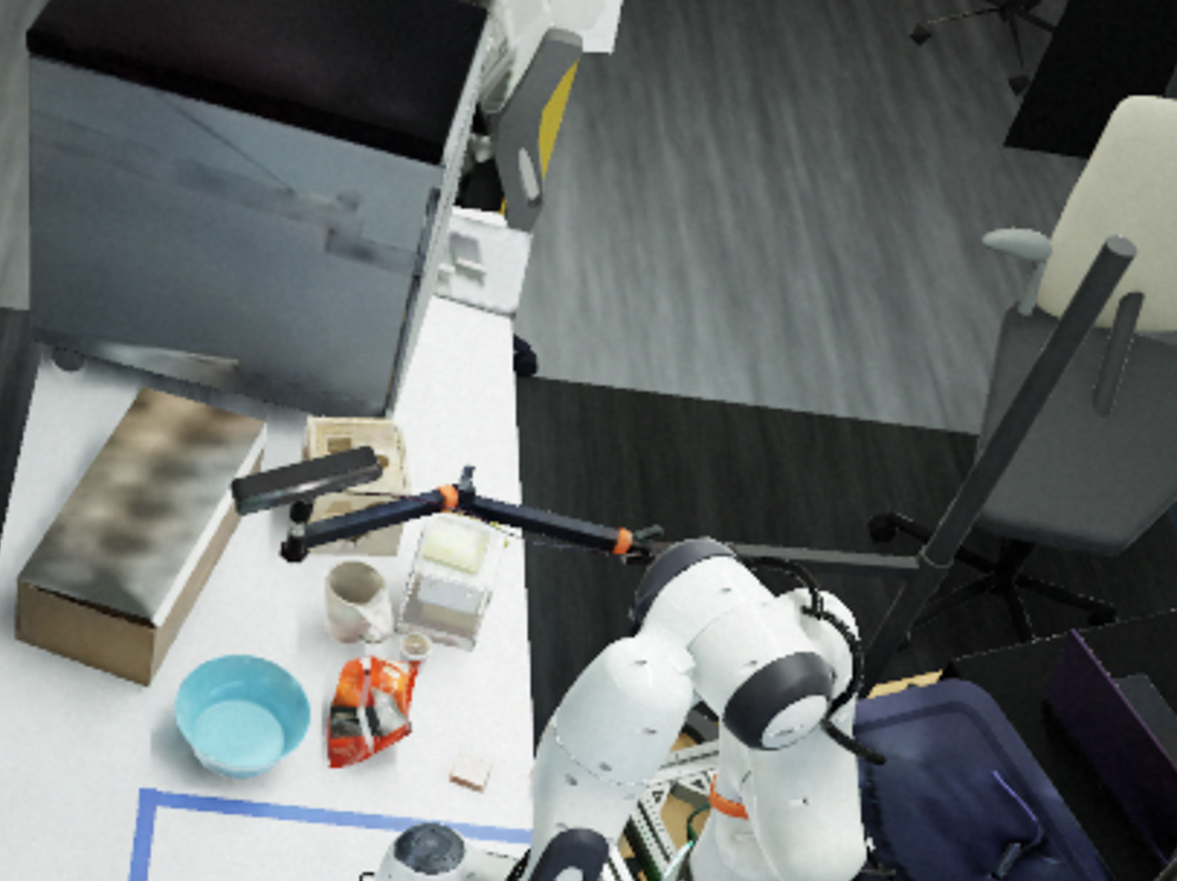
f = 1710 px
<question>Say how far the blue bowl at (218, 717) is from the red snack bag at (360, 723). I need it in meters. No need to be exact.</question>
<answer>0.2</answer>
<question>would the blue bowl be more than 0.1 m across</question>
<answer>Yes.</answer>
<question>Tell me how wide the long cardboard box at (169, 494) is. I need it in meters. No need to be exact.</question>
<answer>0.2</answer>
